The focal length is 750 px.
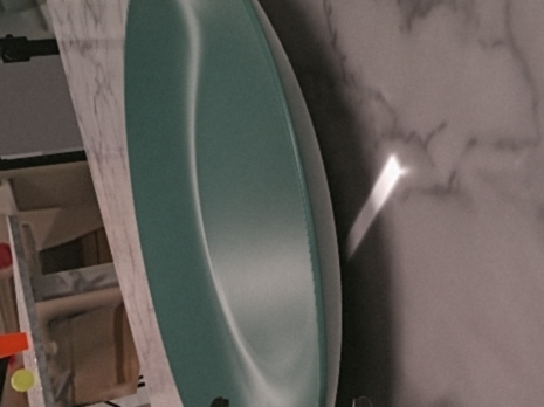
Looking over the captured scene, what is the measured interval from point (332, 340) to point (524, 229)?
5.2cm

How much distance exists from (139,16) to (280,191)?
0.099m

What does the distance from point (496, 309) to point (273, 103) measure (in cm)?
9.3

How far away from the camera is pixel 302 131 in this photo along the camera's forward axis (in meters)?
0.158

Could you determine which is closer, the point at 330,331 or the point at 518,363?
the point at 518,363

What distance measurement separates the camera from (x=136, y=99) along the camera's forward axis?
29.9 cm

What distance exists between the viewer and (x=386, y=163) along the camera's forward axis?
0.165 m

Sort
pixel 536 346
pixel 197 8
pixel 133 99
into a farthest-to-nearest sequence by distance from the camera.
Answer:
pixel 133 99
pixel 197 8
pixel 536 346

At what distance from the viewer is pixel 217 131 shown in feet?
0.843

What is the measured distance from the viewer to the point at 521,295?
129 mm

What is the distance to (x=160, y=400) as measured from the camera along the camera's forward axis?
1.517ft

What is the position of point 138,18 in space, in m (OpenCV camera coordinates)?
(-0.047, -0.066, 0.271)

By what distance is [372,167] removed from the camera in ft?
0.561

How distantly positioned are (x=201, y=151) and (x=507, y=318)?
0.537 feet

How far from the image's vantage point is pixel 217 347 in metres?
0.286

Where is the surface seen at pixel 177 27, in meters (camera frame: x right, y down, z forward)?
(-0.032, -0.060, 0.259)

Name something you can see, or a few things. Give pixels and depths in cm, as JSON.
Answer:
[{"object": "green plate", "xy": [195, 46], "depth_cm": 25.6}]
